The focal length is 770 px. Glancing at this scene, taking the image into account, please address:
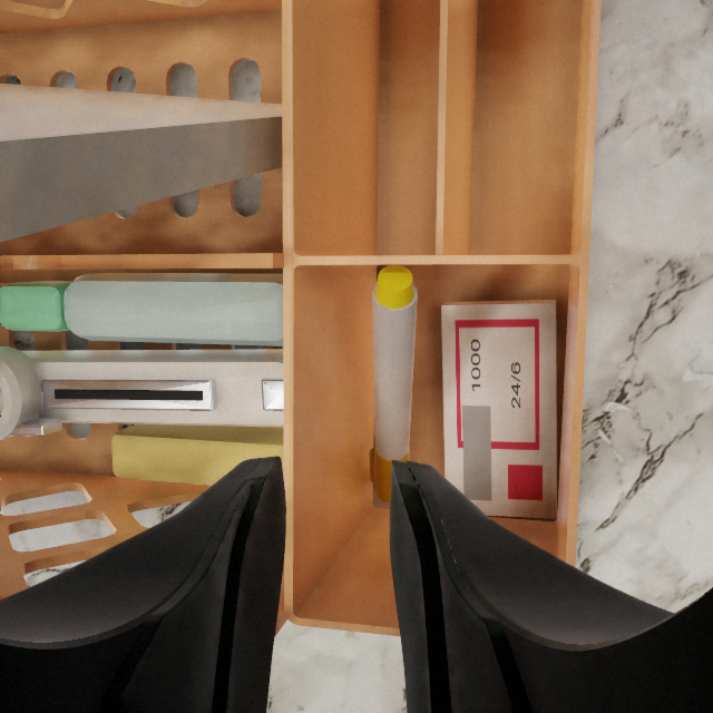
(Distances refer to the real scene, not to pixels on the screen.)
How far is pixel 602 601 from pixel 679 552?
195mm

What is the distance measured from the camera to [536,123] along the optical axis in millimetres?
220

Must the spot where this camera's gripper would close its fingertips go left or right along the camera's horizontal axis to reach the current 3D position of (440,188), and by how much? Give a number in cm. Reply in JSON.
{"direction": "right", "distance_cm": 2.1}

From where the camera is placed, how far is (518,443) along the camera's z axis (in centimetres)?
22.0

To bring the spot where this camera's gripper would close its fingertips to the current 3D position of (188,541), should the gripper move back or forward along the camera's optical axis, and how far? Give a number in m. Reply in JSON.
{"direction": "back", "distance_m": 0.045}

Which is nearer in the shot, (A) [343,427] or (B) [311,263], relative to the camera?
(B) [311,263]

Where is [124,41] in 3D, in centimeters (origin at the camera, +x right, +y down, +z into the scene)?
(-7.8, -10.6, 25.9)

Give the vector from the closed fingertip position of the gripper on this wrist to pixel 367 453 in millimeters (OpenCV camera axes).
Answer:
(6, 15, 110)

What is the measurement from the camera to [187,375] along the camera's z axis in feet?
0.779

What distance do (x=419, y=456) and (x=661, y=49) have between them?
13.9 cm

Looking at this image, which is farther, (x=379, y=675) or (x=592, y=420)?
(x=379, y=675)

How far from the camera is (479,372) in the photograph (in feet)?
0.721

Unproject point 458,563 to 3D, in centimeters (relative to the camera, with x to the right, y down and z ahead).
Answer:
(1.0, 2.1, 7.7)

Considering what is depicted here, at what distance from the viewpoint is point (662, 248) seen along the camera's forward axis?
22.8cm

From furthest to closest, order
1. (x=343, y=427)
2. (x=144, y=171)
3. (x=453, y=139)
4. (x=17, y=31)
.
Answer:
1. (x=17, y=31)
2. (x=343, y=427)
3. (x=453, y=139)
4. (x=144, y=171)

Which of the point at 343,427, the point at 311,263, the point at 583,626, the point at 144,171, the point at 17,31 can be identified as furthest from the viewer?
the point at 17,31

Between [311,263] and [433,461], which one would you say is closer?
[311,263]

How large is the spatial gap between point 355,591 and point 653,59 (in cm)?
17.0

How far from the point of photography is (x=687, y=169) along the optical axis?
0.223 metres

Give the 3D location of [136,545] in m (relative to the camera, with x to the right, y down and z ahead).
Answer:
(-0.023, 0.020, 0.080)

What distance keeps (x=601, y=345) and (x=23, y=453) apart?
212 mm

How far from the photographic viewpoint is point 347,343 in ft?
0.678

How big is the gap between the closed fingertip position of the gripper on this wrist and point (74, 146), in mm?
61

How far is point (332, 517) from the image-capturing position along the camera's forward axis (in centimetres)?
20.0

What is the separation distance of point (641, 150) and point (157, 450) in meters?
0.175

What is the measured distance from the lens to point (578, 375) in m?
0.150

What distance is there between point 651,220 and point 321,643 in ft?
0.588
